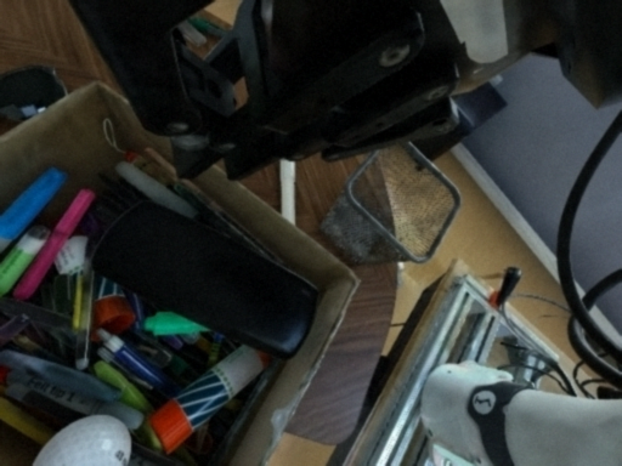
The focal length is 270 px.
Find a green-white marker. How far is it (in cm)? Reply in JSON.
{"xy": [30, 240], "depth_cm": 17.7}
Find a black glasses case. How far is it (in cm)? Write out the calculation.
Pixel: (248, 284)
Opposite edges: (108, 228), (310, 329)
Size in pixels = √((310 - 108)² + (329 - 228)²) = 226 px
Physical size ≈ 15.7 cm
Depth = focal length × physical size / size in pixels = 270 × 15.7 / 226 = 18.8 cm
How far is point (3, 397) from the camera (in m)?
0.159
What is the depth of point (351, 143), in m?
0.098
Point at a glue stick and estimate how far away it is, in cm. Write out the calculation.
Pixel: (204, 390)
Opposite edges: (194, 382), (217, 410)
Size in pixels = √((217 - 194)² + (410 - 382)²) = 36 px
Physical size ≈ 2.5 cm
Depth = focal length × physical size / size in pixels = 270 × 2.5 / 36 = 18.8 cm
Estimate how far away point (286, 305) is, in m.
0.195
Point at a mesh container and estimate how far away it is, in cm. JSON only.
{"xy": [358, 251], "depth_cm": 28.5}
